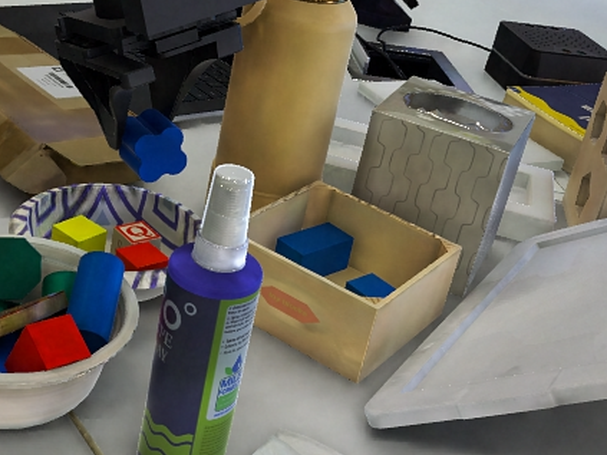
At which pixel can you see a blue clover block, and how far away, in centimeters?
(157, 160), 66.9 centimeters

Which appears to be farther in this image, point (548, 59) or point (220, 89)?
point (548, 59)

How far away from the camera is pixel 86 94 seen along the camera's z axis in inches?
26.38

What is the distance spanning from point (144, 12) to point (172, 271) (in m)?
0.137

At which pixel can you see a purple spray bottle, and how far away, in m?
(205, 386), 0.536 m

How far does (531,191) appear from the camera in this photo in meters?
0.974

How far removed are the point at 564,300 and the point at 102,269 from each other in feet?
1.063

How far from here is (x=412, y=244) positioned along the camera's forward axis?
0.791 m

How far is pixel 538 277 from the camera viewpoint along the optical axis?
803mm

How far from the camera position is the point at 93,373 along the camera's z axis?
23.28 inches

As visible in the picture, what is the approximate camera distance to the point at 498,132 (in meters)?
0.801

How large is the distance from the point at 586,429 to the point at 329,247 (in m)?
0.223

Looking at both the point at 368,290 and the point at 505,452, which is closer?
the point at 505,452

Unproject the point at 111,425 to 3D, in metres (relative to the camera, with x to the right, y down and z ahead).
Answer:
(-0.116, 0.119, 0.611)

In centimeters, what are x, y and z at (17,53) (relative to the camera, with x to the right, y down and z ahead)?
(-28.4, -17.2, 97.8)

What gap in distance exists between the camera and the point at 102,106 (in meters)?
0.670

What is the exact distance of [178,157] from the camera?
0.676 metres

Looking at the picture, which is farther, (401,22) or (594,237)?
(401,22)

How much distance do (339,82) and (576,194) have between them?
0.311 meters
